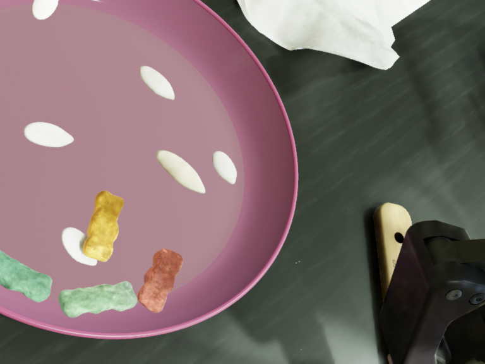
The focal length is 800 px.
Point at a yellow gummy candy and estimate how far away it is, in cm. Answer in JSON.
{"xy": [108, 213], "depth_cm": 32.8}
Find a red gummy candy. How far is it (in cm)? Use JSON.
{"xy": [157, 278], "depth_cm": 32.3}
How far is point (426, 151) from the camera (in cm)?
45.9
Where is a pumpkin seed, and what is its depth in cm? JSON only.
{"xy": [68, 236], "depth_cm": 32.0}
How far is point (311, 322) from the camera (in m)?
0.367
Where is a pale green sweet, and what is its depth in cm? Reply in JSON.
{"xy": [71, 299], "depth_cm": 30.1}
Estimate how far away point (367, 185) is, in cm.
42.4
